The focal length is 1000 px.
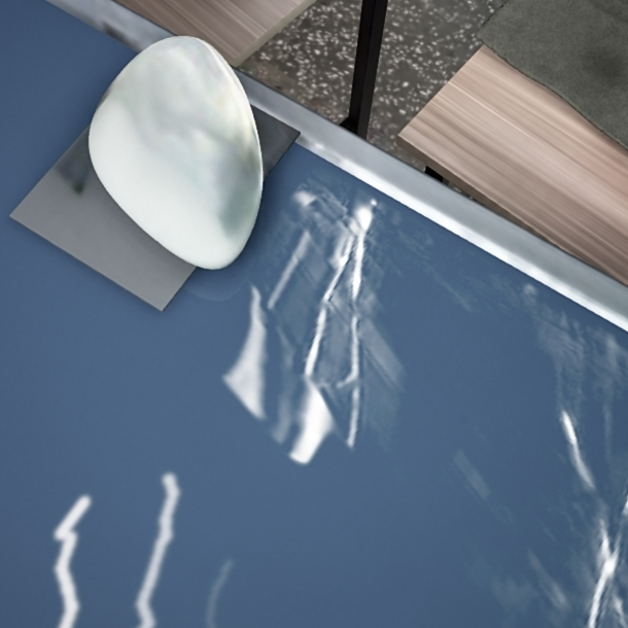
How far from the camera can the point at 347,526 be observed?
392 millimetres

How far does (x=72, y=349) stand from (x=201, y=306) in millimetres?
57

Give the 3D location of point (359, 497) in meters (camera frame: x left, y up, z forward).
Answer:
(-0.018, -0.072, 0.397)

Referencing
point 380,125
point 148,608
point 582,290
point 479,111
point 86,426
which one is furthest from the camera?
point 380,125

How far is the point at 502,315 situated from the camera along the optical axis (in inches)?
16.96

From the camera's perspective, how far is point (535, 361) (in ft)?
1.387

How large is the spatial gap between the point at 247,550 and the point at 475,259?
0.523ft

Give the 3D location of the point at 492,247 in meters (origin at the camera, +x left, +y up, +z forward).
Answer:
(-0.079, 0.029, 0.443)

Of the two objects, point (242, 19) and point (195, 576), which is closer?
point (195, 576)

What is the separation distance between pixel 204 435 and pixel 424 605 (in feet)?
0.354

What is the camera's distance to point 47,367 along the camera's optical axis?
1.357ft

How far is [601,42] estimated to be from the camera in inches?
34.28

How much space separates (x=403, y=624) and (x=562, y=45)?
0.627 meters

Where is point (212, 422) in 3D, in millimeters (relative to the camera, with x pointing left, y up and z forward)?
(41, -44, 407)

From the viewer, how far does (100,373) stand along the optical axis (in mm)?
414

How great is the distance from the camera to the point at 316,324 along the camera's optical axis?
42.6cm

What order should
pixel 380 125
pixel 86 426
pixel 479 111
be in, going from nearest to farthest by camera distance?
1. pixel 86 426
2. pixel 479 111
3. pixel 380 125

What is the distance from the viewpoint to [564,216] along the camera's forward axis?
0.809 metres

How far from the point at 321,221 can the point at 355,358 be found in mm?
67

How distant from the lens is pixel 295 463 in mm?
401

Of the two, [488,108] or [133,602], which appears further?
[488,108]

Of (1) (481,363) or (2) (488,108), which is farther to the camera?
(2) (488,108)

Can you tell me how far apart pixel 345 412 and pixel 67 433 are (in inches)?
4.45
